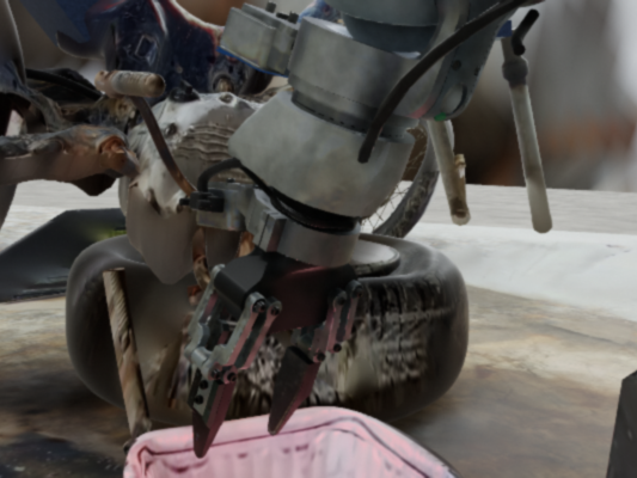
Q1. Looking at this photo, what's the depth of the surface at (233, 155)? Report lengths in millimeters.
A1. About 409 millimeters from the camera.

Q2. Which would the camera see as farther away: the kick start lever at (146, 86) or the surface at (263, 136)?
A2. Probably the kick start lever at (146, 86).

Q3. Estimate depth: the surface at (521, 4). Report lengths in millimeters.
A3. It's about 300 millimeters away.

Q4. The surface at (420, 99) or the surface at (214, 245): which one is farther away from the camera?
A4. The surface at (214, 245), by depth.

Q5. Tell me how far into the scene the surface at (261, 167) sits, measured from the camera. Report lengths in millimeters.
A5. 389 millimeters or so.

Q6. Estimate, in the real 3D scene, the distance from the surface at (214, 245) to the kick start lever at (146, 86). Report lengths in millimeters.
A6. I'd say 259 millimeters.

